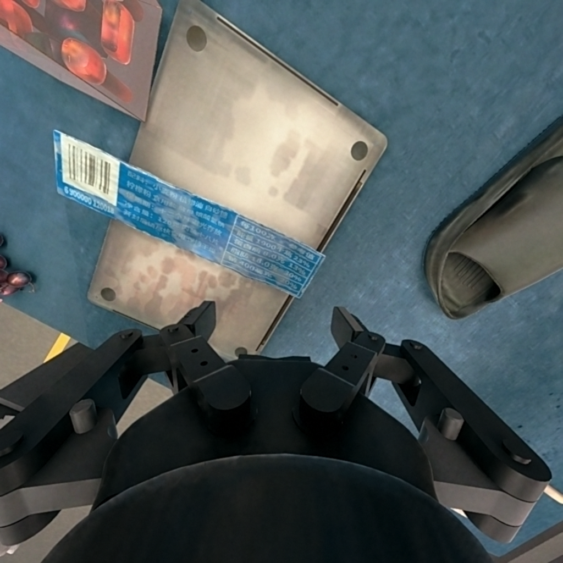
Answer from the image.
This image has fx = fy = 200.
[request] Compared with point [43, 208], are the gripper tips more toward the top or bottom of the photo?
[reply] The gripper tips are closer to the bottom edge than point [43, 208].
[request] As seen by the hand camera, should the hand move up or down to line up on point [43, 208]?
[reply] Looks like up.
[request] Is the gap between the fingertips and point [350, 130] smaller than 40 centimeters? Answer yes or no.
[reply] yes
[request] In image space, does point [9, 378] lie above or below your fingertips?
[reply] Point [9, 378] appears below the fingertips in the image.
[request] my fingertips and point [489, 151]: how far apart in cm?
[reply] Approximately 27.6 centimeters.
